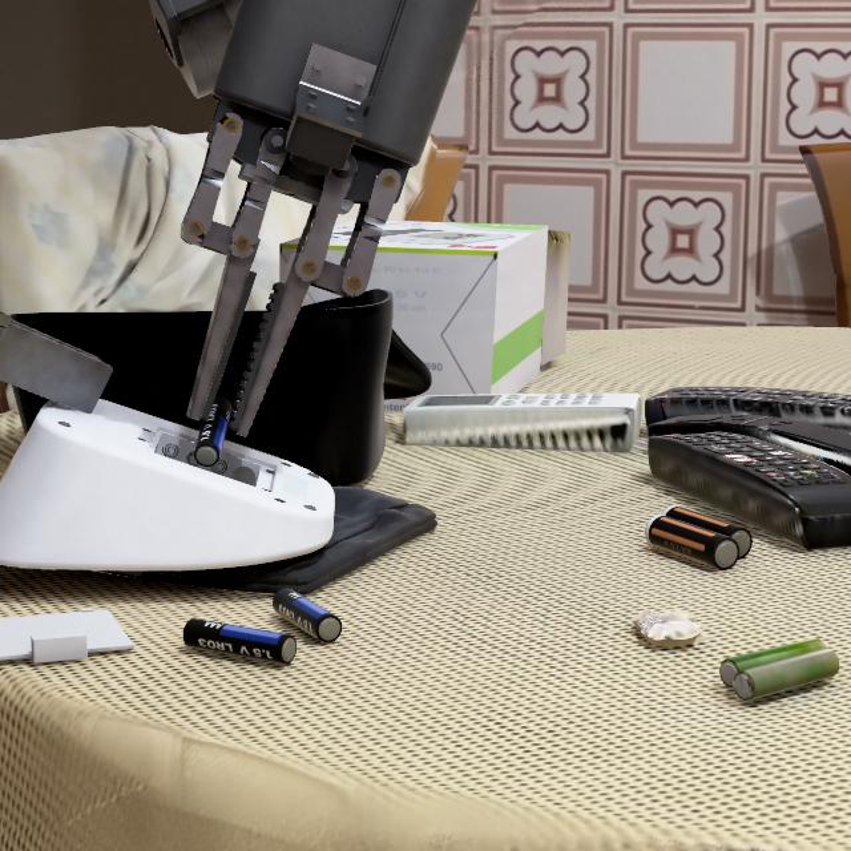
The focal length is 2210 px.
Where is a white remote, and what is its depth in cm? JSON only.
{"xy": [422, 422], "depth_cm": 117.3}
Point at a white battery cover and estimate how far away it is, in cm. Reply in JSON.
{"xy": [25, 629], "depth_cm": 81.3}
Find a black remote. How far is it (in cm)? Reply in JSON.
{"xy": [810, 509], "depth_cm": 94.1}
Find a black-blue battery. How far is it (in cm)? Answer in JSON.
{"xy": [221, 407], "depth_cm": 90.7}
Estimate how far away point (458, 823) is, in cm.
63.7
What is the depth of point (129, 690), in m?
0.75
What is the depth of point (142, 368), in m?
1.05
